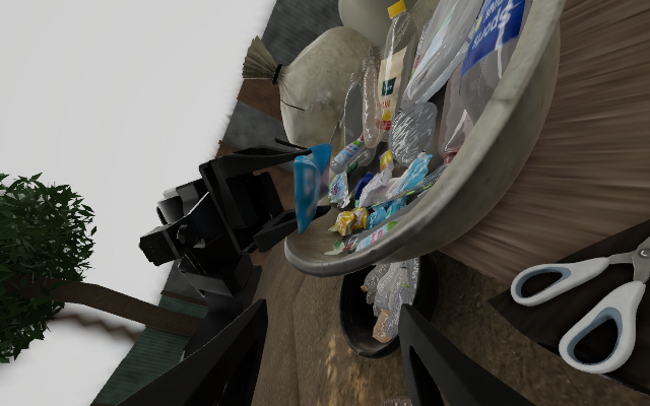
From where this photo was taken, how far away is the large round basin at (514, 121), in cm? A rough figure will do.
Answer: 18
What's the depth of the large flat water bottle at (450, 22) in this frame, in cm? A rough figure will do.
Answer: 35
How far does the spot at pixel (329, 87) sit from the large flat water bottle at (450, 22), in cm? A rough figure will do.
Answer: 37
